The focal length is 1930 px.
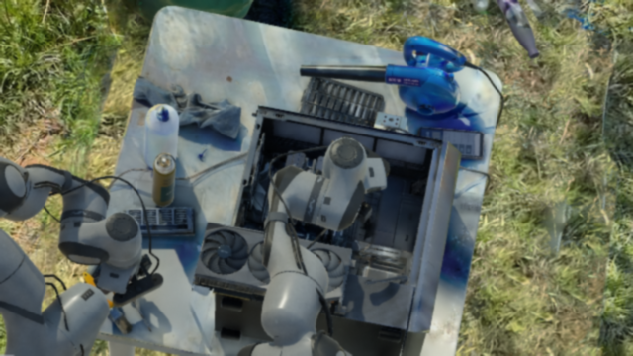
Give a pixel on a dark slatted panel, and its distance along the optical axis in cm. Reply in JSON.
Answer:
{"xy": [370, 121], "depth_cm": 469.5}

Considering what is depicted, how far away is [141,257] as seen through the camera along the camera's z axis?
4.301 meters

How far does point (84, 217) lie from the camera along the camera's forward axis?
13.713 feet

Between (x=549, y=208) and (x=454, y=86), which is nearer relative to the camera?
(x=454, y=86)

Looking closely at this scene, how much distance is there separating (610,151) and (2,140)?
1.724m

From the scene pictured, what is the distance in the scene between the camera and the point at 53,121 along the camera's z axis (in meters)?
5.441

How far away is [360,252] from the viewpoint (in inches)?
177.14

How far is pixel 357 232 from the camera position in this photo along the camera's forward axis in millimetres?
4549

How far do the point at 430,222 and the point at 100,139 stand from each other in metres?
1.393

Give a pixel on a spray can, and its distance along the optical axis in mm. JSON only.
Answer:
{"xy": [168, 168], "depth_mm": 4403}

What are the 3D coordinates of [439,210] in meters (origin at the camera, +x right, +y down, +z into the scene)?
(0.278, 0.073, 4.369)

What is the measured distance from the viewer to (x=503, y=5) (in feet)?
18.447

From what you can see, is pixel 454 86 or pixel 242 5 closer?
pixel 454 86

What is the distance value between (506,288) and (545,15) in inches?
34.41

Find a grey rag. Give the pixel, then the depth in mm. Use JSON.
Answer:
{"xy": [218, 111], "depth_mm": 4647}

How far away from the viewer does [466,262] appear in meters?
4.569

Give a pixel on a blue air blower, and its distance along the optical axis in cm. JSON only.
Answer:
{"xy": [428, 93], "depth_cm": 461.7}

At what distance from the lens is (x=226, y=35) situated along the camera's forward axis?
15.673ft

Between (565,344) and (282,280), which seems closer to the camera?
(282,280)

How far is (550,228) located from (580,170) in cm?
20.6

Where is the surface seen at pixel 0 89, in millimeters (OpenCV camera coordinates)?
(-893, -250, 5463)
